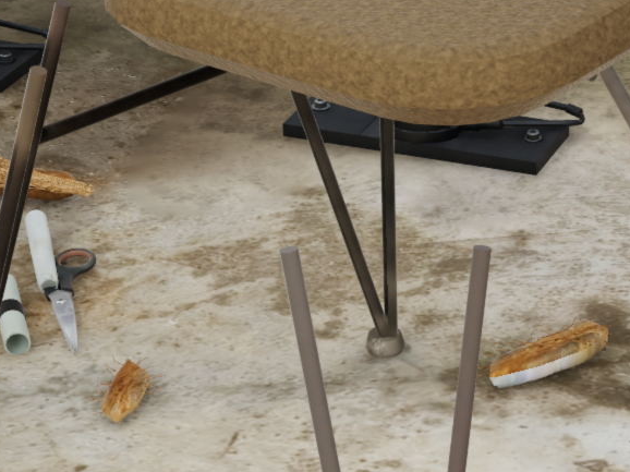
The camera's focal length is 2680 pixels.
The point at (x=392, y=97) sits 4.0 feet from the camera.
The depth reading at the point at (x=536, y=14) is 4.0 feet.
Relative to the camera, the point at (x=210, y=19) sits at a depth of 4.1 feet.
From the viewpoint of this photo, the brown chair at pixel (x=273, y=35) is 4.1 feet away.
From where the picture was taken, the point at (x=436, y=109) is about 4.0 feet away.
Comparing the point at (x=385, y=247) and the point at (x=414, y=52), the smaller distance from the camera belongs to the point at (x=414, y=52).
